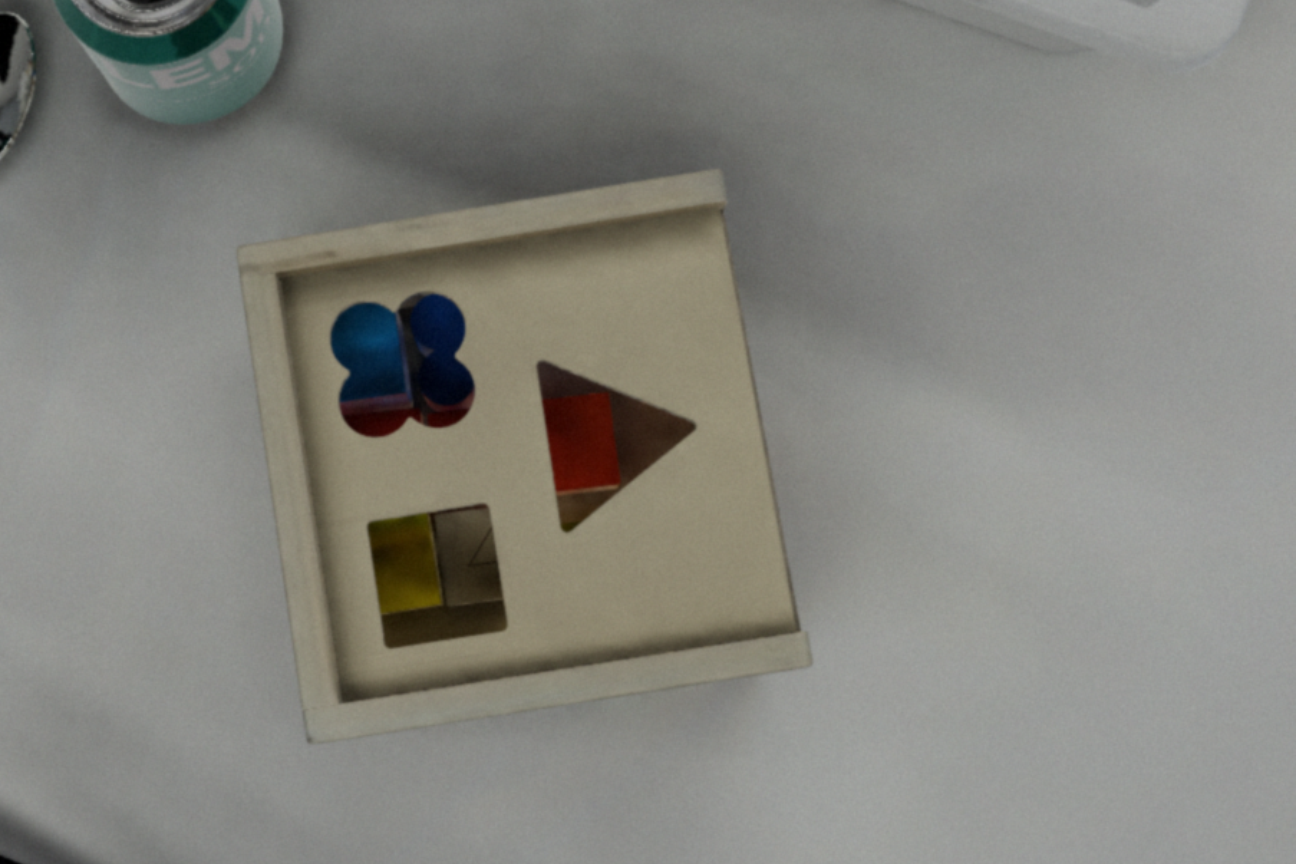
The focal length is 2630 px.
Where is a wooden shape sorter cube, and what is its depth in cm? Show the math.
Pixel: (726, 606)
Edge pixels: (480, 206), (560, 705)
Apparent size = √((560 - 480)² + (705 - 206)²) = 505 px
True size ≈ 13.9 cm
Depth = focal length · true size / apparent size = 2630 · 13.9 / 505 = 72.4 cm
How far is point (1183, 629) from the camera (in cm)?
85.1
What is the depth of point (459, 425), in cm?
74.7
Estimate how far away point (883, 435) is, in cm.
86.9
